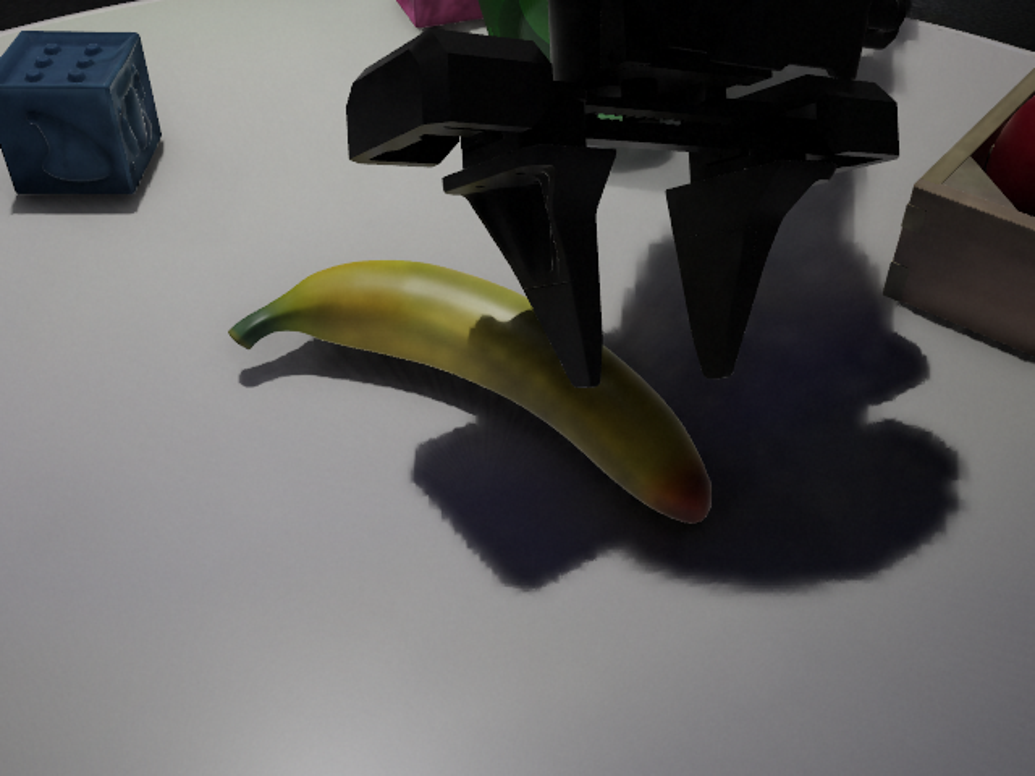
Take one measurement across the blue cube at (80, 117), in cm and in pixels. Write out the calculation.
Physical size ≈ 7.5 cm
Endpoints: (80, 31), (80, 193)
Apparent size = 193 - 31 = 162 px
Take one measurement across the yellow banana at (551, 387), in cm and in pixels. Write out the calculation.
Physical size ≈ 15.7 cm
Endpoints: (296, 286), (695, 445)
Apparent size = sqrt((695 - 296)^2 + (445 - 286)^2) = 430 px
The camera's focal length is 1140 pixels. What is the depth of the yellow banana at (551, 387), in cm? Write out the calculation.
Distance from the camera = focal length * physical size / apparent size = 1140 * 15.7 / 430 = 41.6 cm
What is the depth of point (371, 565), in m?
0.358
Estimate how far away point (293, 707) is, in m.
0.320
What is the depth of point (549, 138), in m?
0.330
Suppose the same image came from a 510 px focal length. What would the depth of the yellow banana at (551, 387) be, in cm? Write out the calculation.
Distance from the camera = focal length * physical size / apparent size = 510 * 15.7 / 430 = 18.6 cm
